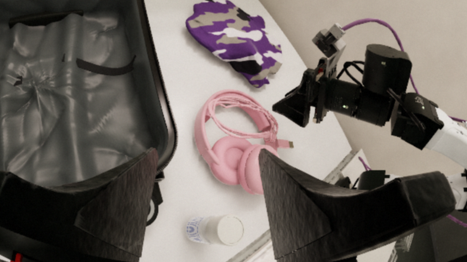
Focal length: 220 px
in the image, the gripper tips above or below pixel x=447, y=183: above
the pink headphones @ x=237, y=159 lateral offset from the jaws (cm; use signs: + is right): +4
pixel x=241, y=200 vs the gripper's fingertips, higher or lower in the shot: lower
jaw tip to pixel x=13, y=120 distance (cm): 34
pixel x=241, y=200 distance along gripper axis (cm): 7
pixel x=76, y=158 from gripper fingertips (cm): 24
